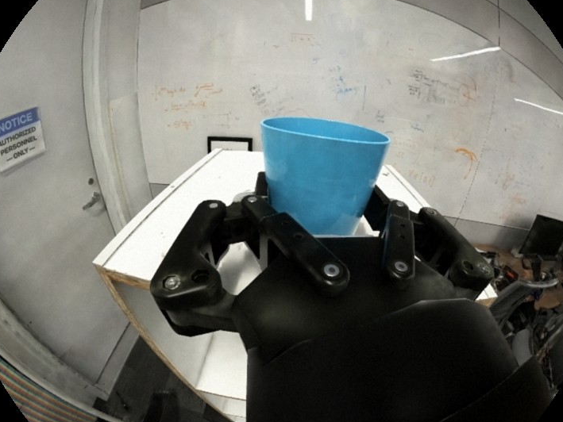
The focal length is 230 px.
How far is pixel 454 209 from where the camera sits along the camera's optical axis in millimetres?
1204

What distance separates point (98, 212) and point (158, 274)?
1465 millimetres

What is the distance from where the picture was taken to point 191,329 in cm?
6.8

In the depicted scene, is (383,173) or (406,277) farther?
(383,173)

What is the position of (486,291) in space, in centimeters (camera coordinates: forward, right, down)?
(11.5, 15.9, 6.1)

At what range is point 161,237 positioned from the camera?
15.8cm

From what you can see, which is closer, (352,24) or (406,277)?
(406,277)

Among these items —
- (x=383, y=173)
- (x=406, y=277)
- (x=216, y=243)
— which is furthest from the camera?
(x=383, y=173)

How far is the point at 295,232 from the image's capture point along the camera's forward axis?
0.080 meters

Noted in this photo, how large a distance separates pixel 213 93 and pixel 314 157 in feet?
3.947

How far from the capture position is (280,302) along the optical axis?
6.2 centimetres

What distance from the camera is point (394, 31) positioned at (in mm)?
772

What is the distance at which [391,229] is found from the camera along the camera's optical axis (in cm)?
8.5

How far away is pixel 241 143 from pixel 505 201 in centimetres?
191.8

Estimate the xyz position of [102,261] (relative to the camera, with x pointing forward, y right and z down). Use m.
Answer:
(0.125, -0.130, 0.036)

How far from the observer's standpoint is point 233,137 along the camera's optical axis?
1.166 m

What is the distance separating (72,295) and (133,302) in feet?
4.295
